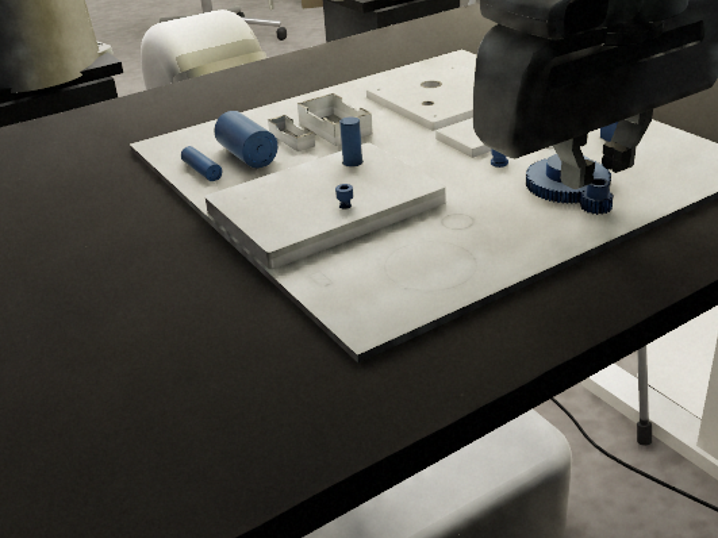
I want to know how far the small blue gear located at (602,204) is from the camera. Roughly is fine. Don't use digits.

twenty-four inches

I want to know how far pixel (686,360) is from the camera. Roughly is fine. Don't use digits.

fifty-nine inches

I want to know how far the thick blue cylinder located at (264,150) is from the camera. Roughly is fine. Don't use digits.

twenty-eight inches

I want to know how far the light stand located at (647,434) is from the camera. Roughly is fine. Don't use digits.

fifty-eight inches

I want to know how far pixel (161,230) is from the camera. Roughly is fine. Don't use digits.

twenty-five inches

